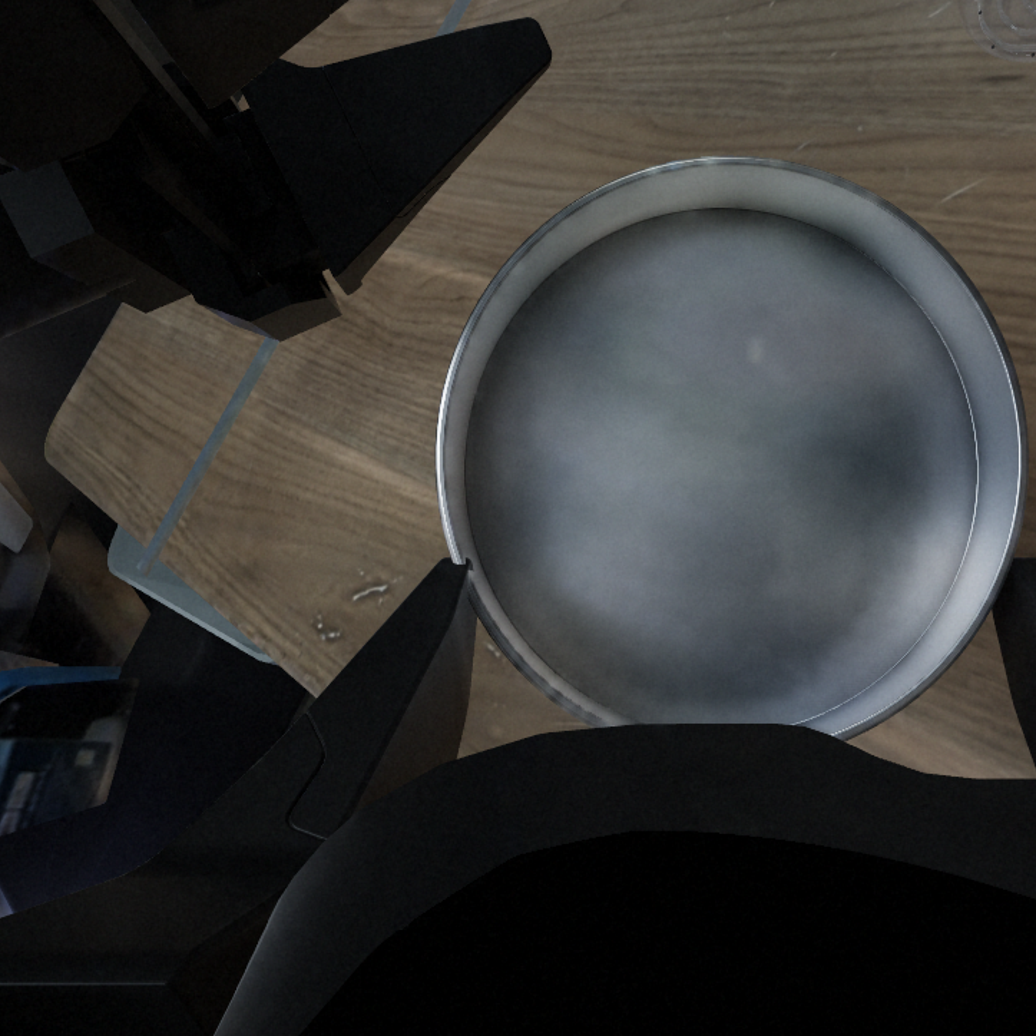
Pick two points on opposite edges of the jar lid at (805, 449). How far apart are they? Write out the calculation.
Physical span ~ 8.5 cm
Edges: (435, 428), (1028, 462)
Span in the image = sqrt((1028 - 435)**2 + (462 - 428)**2) = 594 px
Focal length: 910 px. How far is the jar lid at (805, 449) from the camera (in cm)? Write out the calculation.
Depth = focal length * physical span / span in the image = 910 * 8.5 / 594 = 13.0 cm
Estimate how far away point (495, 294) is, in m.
0.13
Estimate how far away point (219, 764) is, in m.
1.62
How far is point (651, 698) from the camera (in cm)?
13.8
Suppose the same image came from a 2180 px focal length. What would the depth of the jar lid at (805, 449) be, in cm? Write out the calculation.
Depth = focal length * physical span / span in the image = 2180 * 8.5 / 594 = 31.2 cm
